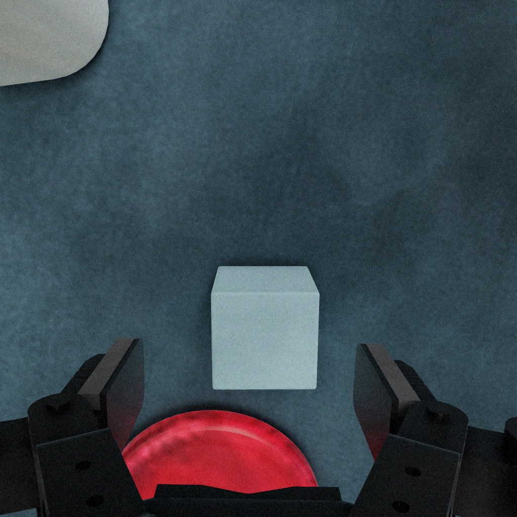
How much should the hand move in the plane perpendicular to the gripper's axis to point right at the spot at (153, 143)? Measure in cm. Digits only. Count right and up as positive.
Answer:
[-4, 7]
Horizontal alignment with the spot at (417, 139) requires moving which way, left or right?
Answer:
right
How far ahead, along the approach direction, is the pale blue-grey cube at (276, 354) from the gripper fingers? Measure in cm. Digits only.
Answer:
2
On the wrist camera, does the arm need to shift up or down to be pointed dead at the spot at (417, 139)?
Answer:
up
how far the spot at (263, 185) from gripper fingers
Measure in cm. Digits only.
Answer:
8
How much farther forward along the gripper's pointing direction is the spot at (153, 143) than the fingertips? Measure in cm. Digits only.
Answer:
6
How far past the fingertips, in the pointing direction, is the spot at (417, 139)? Measure in cm. Digits only.
Answer:
6
